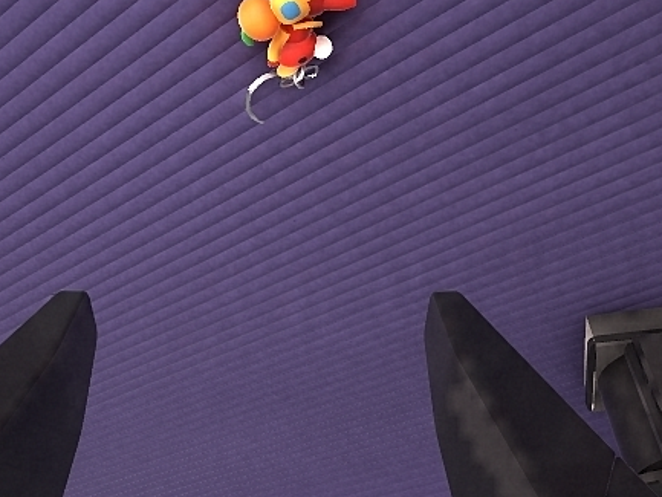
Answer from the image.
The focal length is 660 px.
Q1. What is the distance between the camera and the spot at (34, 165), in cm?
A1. 28.2cm

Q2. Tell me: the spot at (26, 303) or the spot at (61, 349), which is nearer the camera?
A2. the spot at (61, 349)

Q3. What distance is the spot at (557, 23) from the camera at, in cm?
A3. 23.6cm

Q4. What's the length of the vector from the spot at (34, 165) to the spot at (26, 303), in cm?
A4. 10.1cm

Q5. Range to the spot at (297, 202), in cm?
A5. 29.7cm

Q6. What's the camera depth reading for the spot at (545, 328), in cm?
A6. 35.9cm

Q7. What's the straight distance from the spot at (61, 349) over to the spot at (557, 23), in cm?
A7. 21.0cm

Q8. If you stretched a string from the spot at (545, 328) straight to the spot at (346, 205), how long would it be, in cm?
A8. 13.6cm

